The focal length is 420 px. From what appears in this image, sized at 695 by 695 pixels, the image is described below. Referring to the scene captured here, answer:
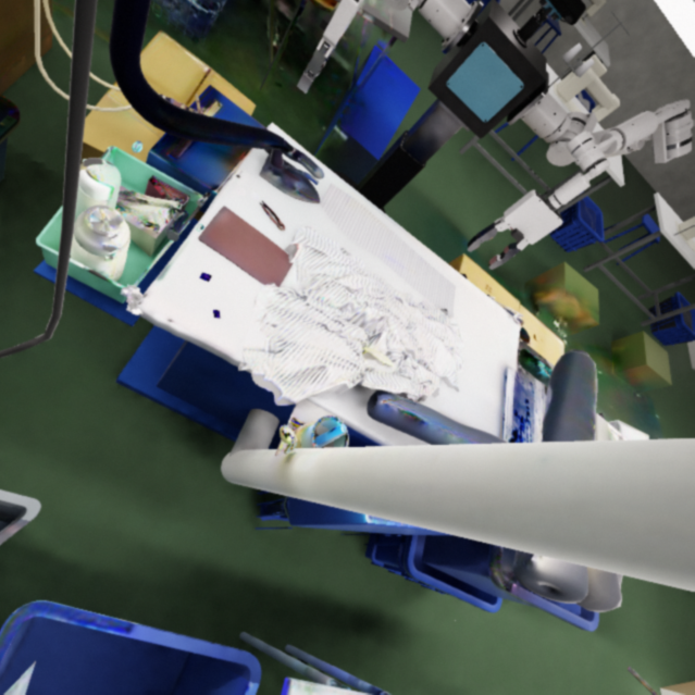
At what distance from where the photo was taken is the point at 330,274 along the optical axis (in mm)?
1262

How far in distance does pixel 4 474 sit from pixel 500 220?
1.83m

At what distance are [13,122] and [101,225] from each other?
86.9cm

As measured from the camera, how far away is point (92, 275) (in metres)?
0.98

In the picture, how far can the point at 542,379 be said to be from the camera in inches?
74.66

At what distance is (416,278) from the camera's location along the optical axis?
152.2 cm

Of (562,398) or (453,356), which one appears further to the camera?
(562,398)

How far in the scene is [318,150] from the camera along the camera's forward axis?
101.39 inches

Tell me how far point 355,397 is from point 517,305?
1.64 metres

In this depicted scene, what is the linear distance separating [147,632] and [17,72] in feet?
7.14

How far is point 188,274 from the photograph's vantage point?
1047mm

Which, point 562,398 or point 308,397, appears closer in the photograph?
point 308,397

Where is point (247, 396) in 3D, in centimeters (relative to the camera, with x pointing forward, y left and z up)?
(143.1, 33.9, -16.6)

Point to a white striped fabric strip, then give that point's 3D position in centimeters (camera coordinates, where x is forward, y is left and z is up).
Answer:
[360,215], at (147.2, -4.6, 46.0)

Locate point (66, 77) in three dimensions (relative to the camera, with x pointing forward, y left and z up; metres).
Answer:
(1.905, 1.269, 1.221)

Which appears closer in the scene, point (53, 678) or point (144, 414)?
point (53, 678)

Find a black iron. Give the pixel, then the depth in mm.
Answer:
(275, 170), 1273 mm

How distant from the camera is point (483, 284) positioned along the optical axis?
234.4 cm

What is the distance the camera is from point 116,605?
1.38 m

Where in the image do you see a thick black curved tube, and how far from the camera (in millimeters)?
(131, 36), 856 millimeters
